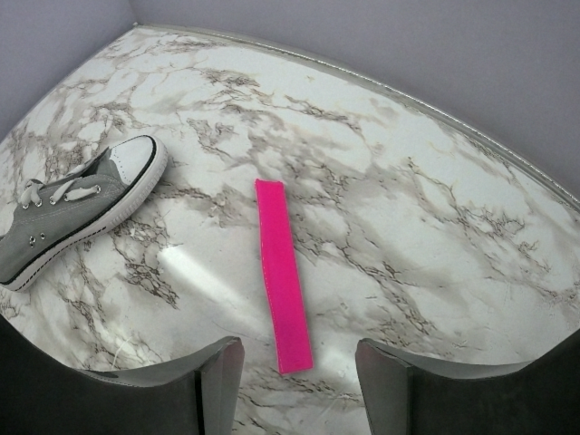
the pink bar seen at <280, 283> range from camera (centimeters): 21.4
the pink bar seen at <280, 283>–the grey shoe seen at <143, 160> distance (centimeters): 17.2
pixel <318, 343> / pixel <107, 388> distance (centimeters): 19.6
depth excess of pixel <279, 67> over the grey shoe seen at <143, 160> (centimeters): 11.4
distance from camera to pixel <236, 33> (centimeters): 43.3
pixel <198, 324> camera range (centimeters): 21.5
camera distance pixel <261, 62> minus pixel <318, 343> (centimeters): 16.9
depth of pixel <107, 388> (centimeters): 2.9
